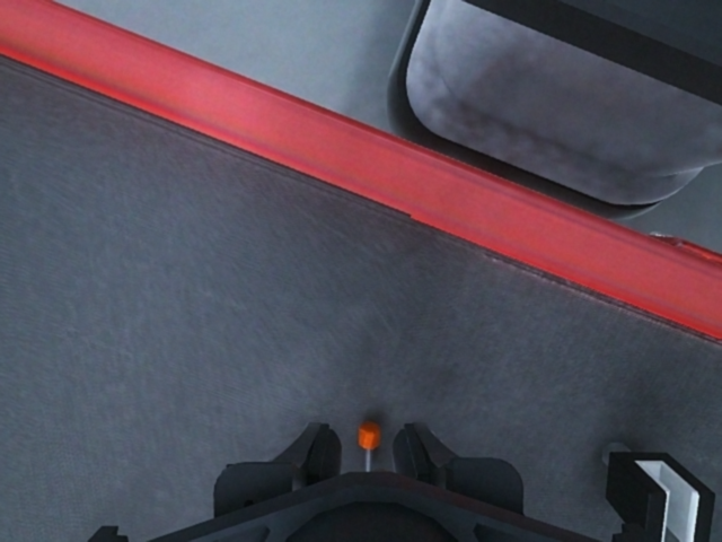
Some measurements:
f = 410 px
<question>Tell me the distance from the viewpoint to the pin at (370,443).</question>
<answer>21.1 cm</answer>
<question>How far does the black slotted block at (657,506) sit from the pin at (370,443)?</question>
<answer>12.6 cm</answer>
<question>Checking: how far is pixel (482,213) from my camera right now?</question>
<answer>20.4 cm</answer>
<question>Distance from camera: which is greater, pixel (120,481) or pixel (308,453)?</question>
<answer>pixel (120,481)</answer>
<question>Could you figure out which of pixel (113,305) and the black slotted block at (657,506) is farther away?</question>
<answer>pixel (113,305)</answer>
<question>Depth estimate for pixel (502,99), please.</question>
<answer>56.1 cm</answer>
